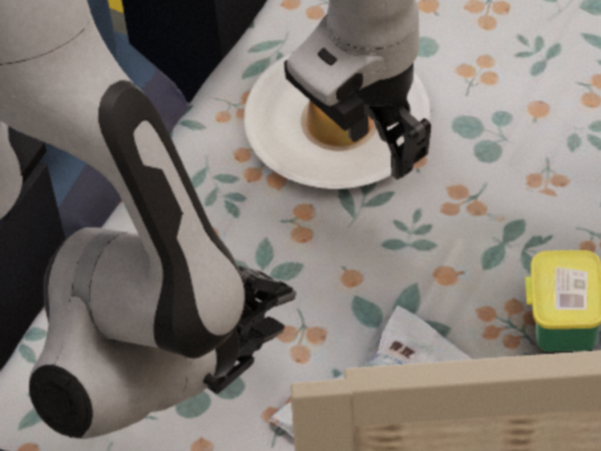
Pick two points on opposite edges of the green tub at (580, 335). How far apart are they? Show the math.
Physical span ≈ 6.1 cm
Opposite edges: (537, 337), (597, 337)
Span in pixels = 597 − 537 = 60 px
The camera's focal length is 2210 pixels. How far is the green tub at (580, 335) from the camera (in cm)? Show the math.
Depth = focal length × physical span / span in pixels = 2210 × 6.1 / 60 = 224.7 cm
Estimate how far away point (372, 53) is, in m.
2.097
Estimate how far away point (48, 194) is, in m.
2.450
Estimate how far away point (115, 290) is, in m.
1.897
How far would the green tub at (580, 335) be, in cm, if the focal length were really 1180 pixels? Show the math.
Depth = focal length × physical span / span in pixels = 1180 × 6.1 / 60 = 120.0 cm
